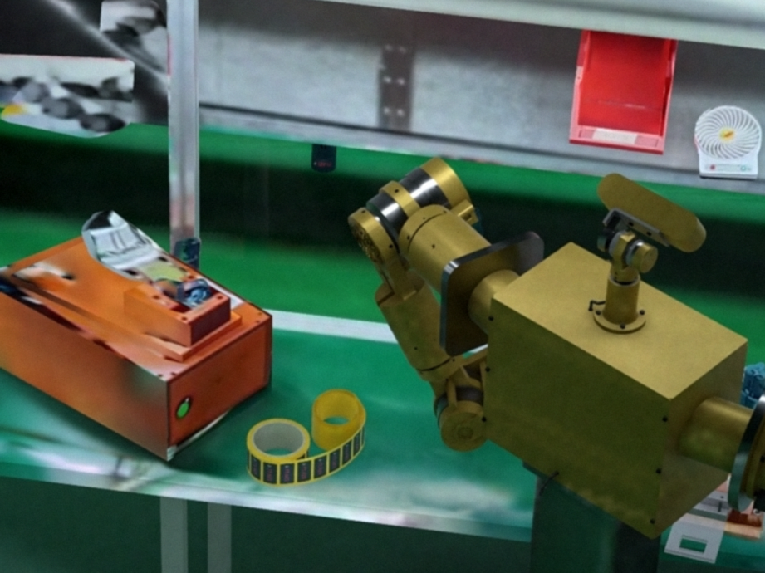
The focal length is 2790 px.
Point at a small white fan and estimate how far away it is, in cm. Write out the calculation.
Position in the image: (738, 149)
Endpoints: (694, 141), (760, 143)
Size in pixels = √((760 - 694)² + (143 - 141)²) = 66 px
Physical size ≈ 10.3 cm
Distance from the camera = focal length × physical size / size in pixels = 2790 × 10.3 / 66 = 435.4 cm
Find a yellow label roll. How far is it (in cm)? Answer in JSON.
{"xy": [289, 434], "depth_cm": 435.3}
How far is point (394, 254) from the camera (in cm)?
403.6
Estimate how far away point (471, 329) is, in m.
3.932
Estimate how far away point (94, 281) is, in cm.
438.3
